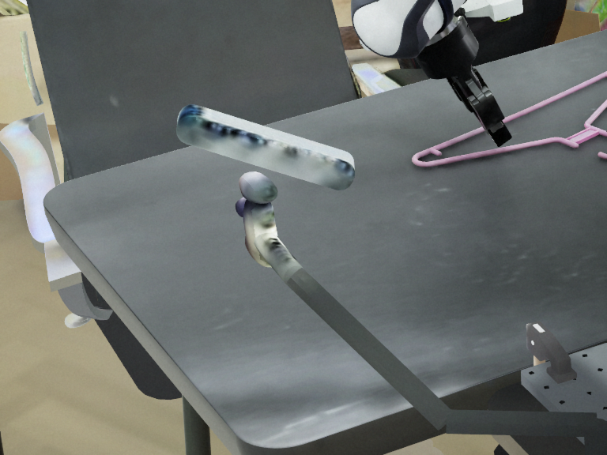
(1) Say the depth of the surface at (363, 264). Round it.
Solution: The surface at (363, 264) sits about 2.3 m away.
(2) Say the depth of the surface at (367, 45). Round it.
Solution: The surface at (367, 45) sits about 2.3 m away.
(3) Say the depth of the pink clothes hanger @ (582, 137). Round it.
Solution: The pink clothes hanger @ (582, 137) sits about 2.6 m away.
